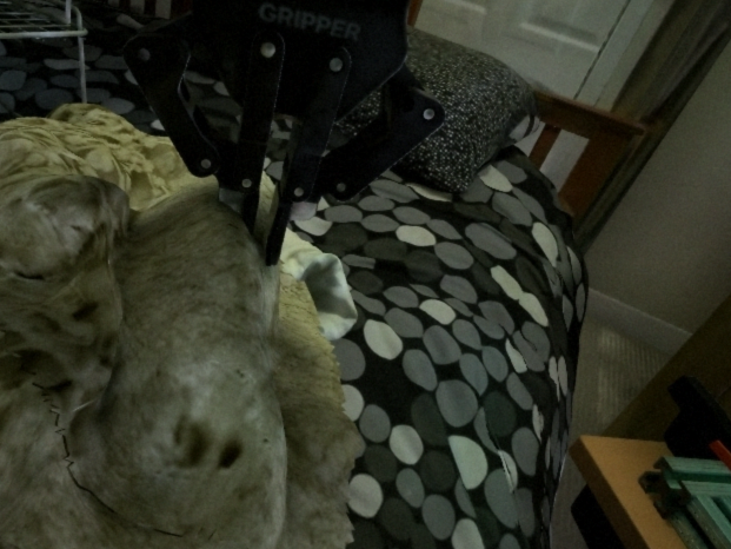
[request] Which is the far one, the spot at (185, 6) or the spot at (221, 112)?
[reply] the spot at (185, 6)
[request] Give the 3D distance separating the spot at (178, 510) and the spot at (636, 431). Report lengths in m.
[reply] 1.587 m
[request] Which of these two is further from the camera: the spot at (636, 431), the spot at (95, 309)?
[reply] the spot at (636, 431)
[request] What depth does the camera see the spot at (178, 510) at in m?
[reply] 0.147 m
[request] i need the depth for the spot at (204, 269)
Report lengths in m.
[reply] 0.175 m
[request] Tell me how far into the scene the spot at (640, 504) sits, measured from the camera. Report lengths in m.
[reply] 0.480 m
